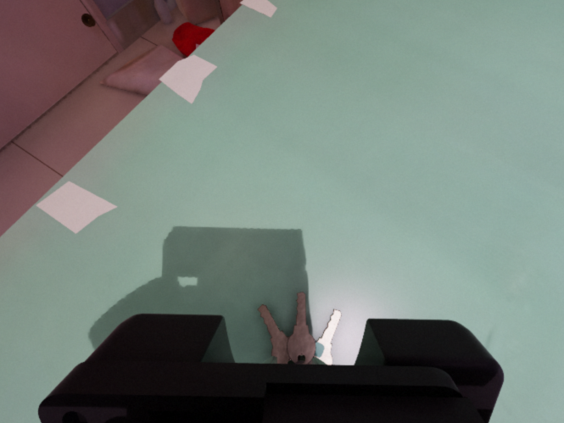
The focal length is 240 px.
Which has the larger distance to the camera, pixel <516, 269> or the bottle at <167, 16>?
The bottle at <167, 16>.
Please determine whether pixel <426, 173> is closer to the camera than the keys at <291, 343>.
No.
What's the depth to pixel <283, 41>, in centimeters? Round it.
25 cm.
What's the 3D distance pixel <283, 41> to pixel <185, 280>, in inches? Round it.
10 in.
